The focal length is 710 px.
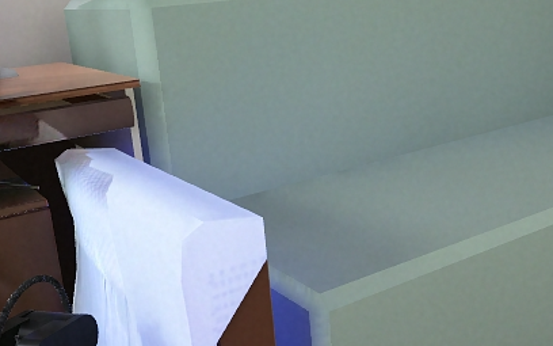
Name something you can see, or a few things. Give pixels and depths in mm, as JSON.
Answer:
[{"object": "white sofa armrest", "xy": [159, 310], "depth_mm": 943}]

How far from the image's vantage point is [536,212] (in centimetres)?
120.8

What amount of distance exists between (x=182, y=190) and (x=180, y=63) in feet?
1.38

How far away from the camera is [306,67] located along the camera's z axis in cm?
150.8

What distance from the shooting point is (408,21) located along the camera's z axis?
163.1cm

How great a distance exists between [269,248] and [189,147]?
33.7 cm

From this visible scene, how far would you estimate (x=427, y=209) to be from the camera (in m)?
1.27

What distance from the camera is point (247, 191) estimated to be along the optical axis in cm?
148.9

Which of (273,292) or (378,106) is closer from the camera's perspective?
(273,292)

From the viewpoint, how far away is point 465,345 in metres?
1.14

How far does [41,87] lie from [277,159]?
495mm

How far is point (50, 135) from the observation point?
123.2 centimetres

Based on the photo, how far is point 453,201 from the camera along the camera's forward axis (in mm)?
1303

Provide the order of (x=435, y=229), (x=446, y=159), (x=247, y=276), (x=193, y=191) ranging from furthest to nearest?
(x=446, y=159) > (x=435, y=229) > (x=193, y=191) > (x=247, y=276)

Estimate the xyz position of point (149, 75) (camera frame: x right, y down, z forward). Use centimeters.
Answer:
(-23.9, -18.5, 134.5)

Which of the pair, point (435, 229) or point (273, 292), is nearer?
point (273, 292)

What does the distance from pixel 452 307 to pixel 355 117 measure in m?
0.61

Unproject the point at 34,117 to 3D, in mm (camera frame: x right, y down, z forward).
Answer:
(-409, -94, 1215)
